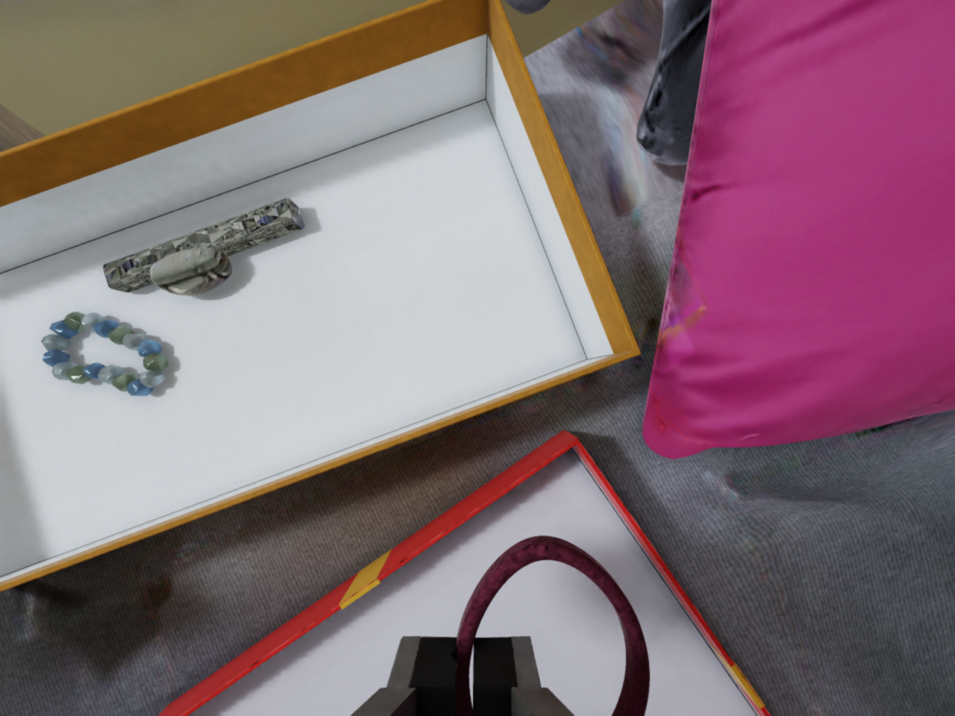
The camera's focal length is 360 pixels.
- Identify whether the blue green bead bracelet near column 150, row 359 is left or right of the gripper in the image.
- I'd say left.
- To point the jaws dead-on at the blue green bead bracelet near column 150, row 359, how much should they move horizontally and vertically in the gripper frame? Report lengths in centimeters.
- Shift 17.8 cm to the left and 8.3 cm up.
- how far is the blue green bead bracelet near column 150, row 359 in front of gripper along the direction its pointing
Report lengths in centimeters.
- The blue green bead bracelet near column 150, row 359: 10.0 cm.
